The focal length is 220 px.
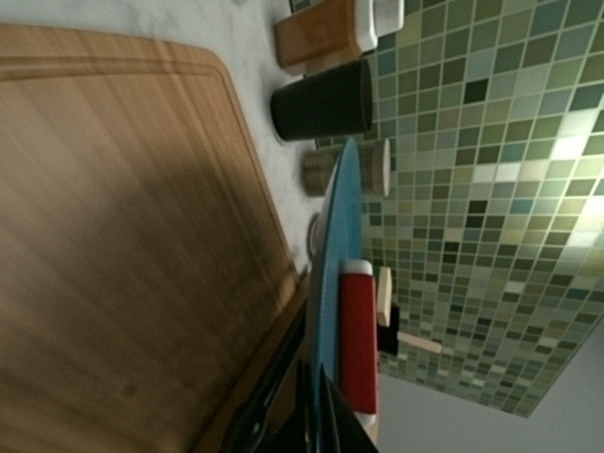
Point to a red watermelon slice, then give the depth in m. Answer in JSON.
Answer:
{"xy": [358, 289], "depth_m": 0.185}

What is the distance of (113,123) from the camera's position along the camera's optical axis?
144mm

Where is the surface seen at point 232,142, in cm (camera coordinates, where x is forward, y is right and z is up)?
(24.0, -7.6, 9.3)

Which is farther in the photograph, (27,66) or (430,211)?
(430,211)

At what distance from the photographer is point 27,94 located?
112 millimetres

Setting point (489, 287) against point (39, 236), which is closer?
point (39, 236)

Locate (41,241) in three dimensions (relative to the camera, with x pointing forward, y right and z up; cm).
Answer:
(11.7, -14.0, -0.8)

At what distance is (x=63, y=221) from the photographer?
0.409ft

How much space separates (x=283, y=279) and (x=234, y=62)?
295 millimetres

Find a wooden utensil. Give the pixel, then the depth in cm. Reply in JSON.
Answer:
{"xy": [431, 347], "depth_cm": 60.5}

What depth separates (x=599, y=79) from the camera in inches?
11.40

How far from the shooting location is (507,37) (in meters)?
0.300

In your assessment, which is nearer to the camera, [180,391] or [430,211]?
[180,391]

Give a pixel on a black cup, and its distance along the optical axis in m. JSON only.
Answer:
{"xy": [304, 105], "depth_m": 0.299}

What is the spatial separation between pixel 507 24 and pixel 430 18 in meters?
0.097

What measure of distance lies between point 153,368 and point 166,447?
0.245 ft

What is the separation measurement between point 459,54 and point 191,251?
0.456m

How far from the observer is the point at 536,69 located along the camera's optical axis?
306 millimetres

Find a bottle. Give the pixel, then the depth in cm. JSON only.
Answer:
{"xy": [314, 36], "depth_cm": 30.4}

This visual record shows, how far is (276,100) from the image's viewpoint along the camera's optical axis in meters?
0.318

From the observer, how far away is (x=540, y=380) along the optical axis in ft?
1.998
